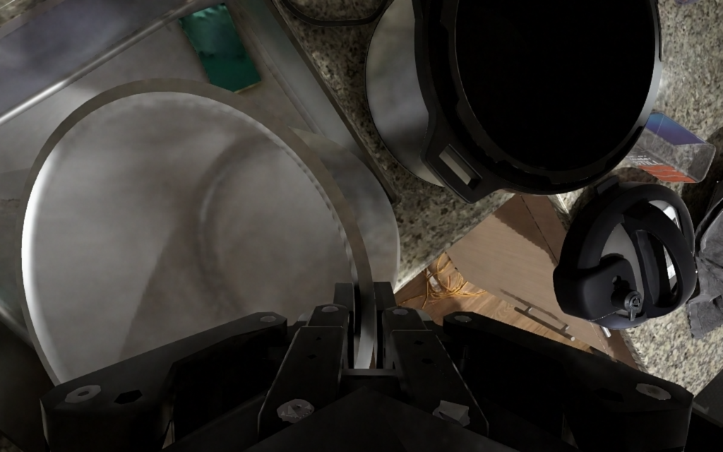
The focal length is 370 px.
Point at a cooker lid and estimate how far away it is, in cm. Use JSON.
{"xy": [620, 279], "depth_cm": 52.3}
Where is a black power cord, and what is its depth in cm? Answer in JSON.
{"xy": [383, 4], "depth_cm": 40.8}
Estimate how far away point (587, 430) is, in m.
0.07
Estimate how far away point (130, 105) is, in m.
0.17
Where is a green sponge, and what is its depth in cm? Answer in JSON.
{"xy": [224, 63], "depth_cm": 52.3}
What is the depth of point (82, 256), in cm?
22.1
